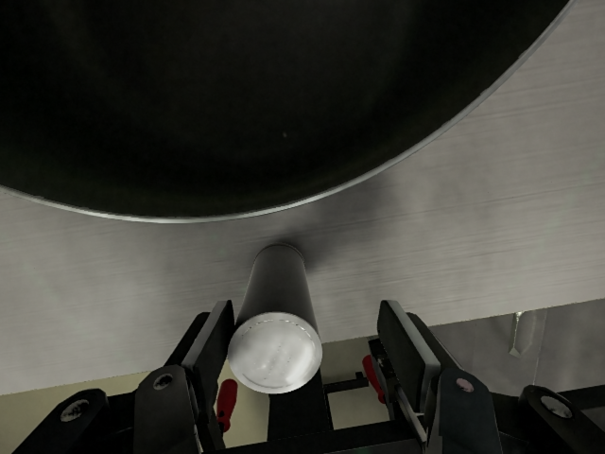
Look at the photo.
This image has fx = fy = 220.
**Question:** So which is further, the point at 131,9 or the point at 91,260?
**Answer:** The point at 91,260.

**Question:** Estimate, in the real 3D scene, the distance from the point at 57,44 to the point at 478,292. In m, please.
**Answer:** About 0.346 m.

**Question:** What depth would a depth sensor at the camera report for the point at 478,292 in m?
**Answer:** About 0.204 m.

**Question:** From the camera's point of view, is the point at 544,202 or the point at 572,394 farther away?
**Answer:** The point at 572,394.

